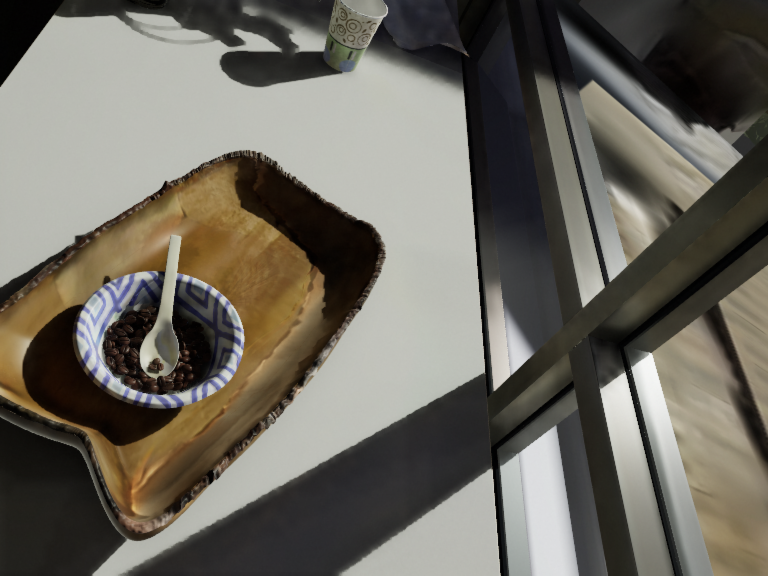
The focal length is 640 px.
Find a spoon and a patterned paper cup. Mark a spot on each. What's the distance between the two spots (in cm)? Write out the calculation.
Spoon: pixel (163, 333), depth ≈ 62.2 cm
Patterned paper cup: pixel (346, 54), depth ≈ 104.3 cm
Difference across the image ≈ 45.4 cm
Depth difference = 104.3 − 62.2 = 42.1 cm
Total distance = √(difference across the image² + depth difference²) = √(45.4² + 42.1²) = 61.9 cm
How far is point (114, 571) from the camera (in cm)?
51.8
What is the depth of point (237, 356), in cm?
61.5
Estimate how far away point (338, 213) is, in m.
0.787
